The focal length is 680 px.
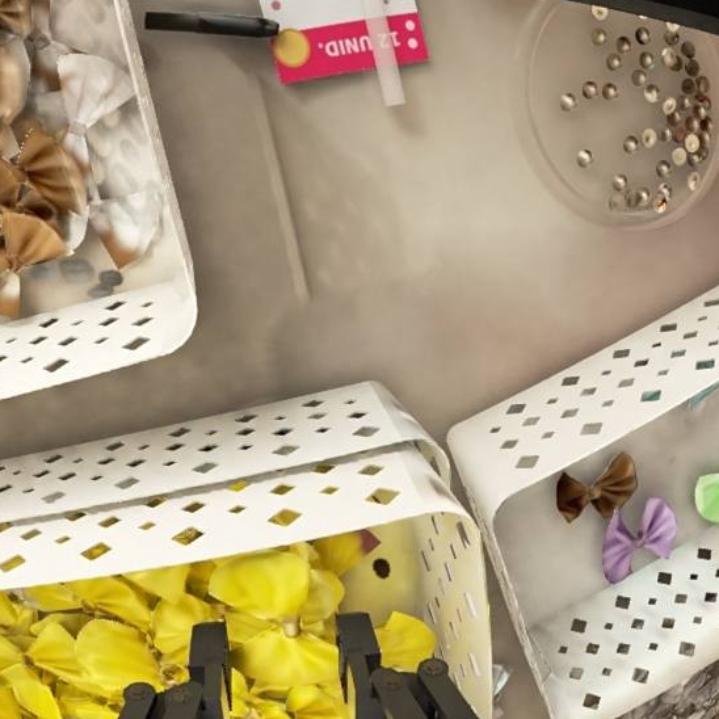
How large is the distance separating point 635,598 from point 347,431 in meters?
0.18

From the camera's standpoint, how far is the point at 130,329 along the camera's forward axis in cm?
18.2

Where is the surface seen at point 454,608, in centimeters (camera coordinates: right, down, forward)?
(3.0, 7.3, 19.1)

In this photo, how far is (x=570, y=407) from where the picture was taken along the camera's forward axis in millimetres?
225

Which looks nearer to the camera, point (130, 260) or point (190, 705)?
point (190, 705)

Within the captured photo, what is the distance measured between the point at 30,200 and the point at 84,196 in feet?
0.07

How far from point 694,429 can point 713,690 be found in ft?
0.55

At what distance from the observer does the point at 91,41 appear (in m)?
0.19

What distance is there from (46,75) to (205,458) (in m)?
0.13

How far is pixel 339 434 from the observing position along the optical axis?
19.3cm

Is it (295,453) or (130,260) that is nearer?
(295,453)

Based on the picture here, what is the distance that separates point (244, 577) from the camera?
0.515ft

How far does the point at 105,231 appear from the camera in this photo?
0.675 ft

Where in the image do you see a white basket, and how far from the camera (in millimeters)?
(80, 463), 207 millimeters

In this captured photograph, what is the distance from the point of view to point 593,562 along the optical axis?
0.29 m

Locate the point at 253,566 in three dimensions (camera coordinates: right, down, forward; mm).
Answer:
(-24, 50, 156)

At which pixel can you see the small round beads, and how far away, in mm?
[688,51], 223 mm

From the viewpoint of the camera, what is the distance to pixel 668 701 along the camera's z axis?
0.31 m

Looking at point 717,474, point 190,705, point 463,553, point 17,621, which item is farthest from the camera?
point 717,474

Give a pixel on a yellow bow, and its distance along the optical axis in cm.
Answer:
[278, 577], 15.7 cm
